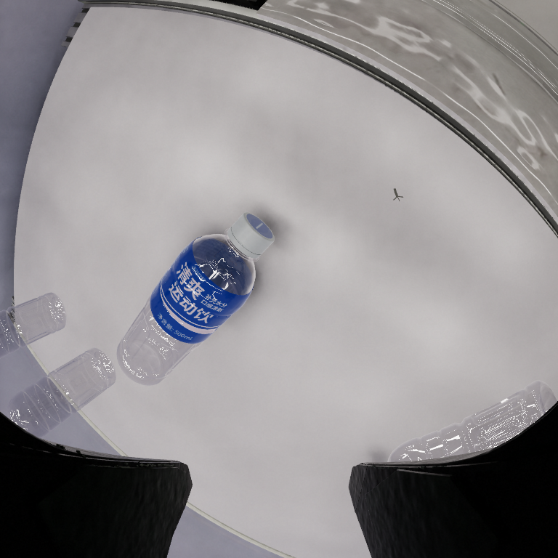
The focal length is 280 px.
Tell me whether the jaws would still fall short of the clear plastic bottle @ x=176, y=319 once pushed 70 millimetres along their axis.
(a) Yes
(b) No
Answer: a
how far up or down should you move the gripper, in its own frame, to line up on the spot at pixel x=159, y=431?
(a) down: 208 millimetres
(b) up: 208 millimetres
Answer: a
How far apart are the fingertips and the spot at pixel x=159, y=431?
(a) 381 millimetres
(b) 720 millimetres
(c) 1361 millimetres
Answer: a
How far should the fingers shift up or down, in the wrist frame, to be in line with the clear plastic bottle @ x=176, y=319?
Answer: up: 17 millimetres
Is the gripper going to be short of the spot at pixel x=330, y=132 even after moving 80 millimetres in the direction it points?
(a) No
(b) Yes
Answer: b
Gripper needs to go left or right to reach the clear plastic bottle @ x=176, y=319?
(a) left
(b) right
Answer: a
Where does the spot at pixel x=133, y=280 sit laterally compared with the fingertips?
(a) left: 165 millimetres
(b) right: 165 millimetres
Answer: a
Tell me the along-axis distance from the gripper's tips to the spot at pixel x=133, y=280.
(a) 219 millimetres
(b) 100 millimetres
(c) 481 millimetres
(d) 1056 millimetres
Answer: a
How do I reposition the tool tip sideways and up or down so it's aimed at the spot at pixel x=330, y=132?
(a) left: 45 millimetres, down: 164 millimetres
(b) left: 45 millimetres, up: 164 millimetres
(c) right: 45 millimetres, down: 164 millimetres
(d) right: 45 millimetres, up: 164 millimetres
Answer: d
